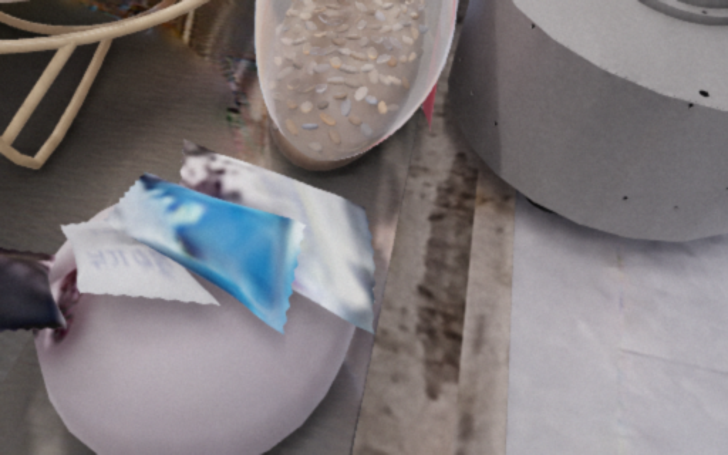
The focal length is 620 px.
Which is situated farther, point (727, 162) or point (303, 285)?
point (727, 162)

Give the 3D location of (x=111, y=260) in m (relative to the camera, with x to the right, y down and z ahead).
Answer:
(-0.083, 0.011, 0.204)

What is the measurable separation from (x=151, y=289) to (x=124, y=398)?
0.039 m

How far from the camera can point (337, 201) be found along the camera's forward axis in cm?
25.0

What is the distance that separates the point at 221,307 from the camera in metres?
0.219

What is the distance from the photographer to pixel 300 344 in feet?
0.741

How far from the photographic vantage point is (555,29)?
2.282 ft

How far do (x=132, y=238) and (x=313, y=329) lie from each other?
0.235ft

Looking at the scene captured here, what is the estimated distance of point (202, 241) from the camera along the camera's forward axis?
0.213 meters

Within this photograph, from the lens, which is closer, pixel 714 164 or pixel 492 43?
pixel 714 164

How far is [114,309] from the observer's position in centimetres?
21.5

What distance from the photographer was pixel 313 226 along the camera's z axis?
9.27 inches

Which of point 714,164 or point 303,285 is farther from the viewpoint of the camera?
point 714,164

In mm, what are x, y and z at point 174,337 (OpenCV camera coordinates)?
(-64, 37, 211)

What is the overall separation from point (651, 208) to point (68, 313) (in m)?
0.714

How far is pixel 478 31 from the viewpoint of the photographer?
31.90 inches

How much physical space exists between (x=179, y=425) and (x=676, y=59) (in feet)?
2.227
